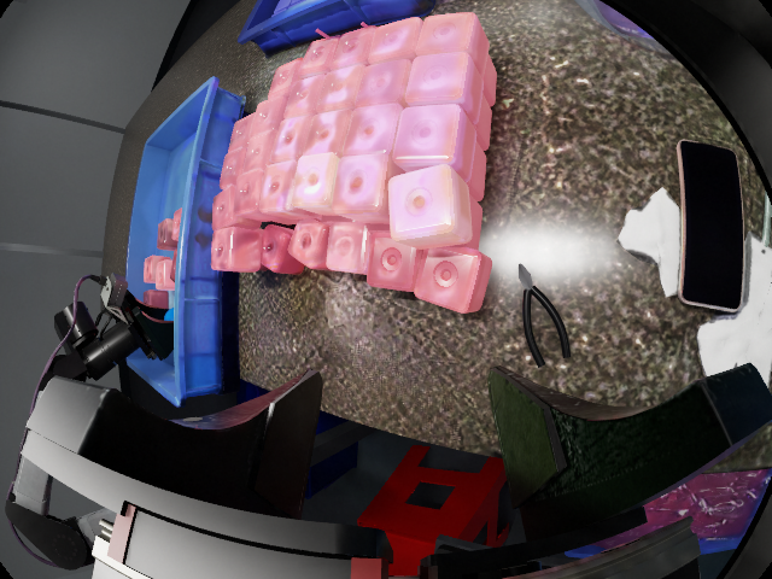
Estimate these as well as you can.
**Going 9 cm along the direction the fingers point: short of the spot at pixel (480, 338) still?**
Yes.

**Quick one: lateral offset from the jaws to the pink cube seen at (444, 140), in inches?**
1.4 in to the right.

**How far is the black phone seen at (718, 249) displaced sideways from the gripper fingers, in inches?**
11.7 in to the right.

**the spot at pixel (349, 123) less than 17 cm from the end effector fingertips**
No.

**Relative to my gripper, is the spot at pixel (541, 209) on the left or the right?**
Right.

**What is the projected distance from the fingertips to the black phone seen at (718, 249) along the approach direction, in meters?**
0.085 m.

